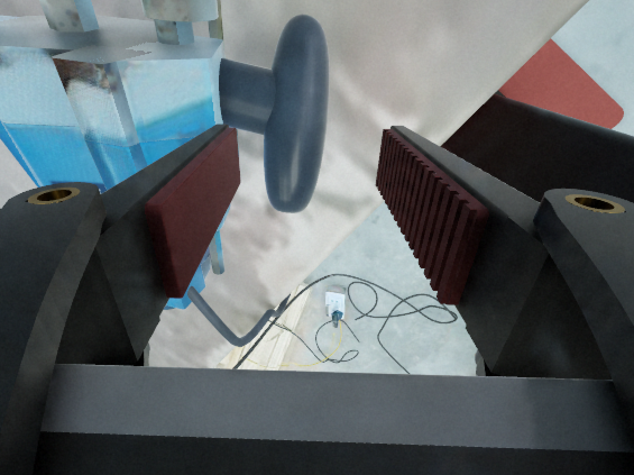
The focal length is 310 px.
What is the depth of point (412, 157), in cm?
8.2
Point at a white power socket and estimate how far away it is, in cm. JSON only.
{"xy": [338, 292], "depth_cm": 121.3}
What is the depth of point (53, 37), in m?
0.15
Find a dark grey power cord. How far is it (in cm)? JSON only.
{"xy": [218, 322], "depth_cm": 24.6}
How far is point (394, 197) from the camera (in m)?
0.10
